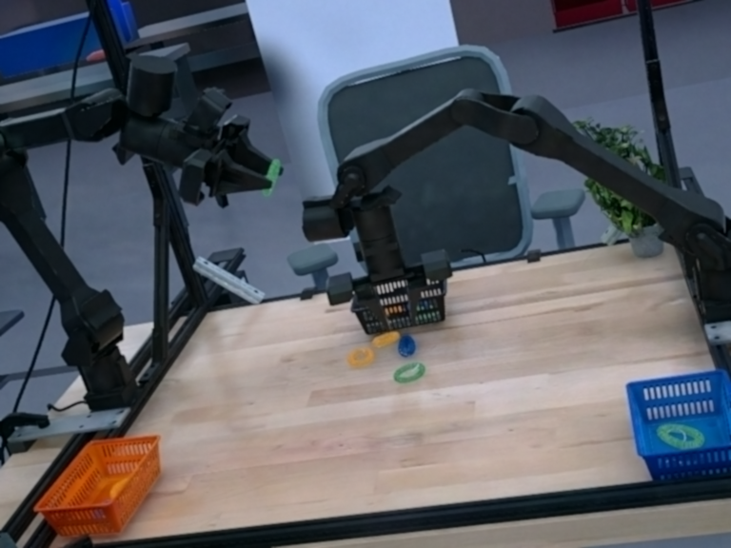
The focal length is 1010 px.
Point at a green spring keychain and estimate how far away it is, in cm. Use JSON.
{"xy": [660, 430], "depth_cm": 115.3}
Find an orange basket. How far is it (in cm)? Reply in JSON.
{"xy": [93, 525], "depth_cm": 128.1}
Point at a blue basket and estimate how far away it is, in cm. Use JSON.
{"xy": [653, 451], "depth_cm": 113.4}
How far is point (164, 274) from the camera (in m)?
1.730
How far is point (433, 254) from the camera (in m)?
1.492
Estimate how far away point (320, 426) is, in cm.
138.2
